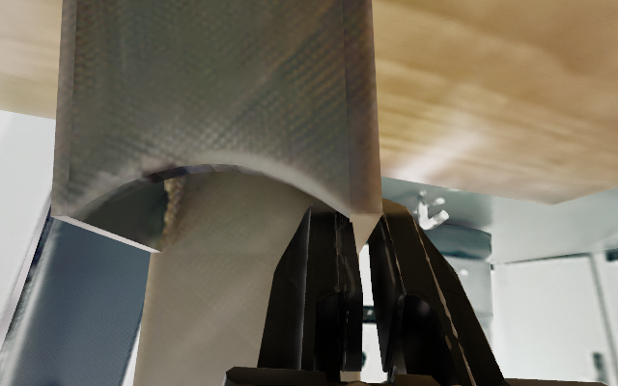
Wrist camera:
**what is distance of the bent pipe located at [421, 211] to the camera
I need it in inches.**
The depth is 60.5 inches.

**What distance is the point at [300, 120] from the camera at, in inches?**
2.9 inches.

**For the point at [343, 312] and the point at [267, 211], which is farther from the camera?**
The point at [267, 211], it's more distant.

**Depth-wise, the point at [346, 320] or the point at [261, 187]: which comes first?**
The point at [346, 320] sits closer.

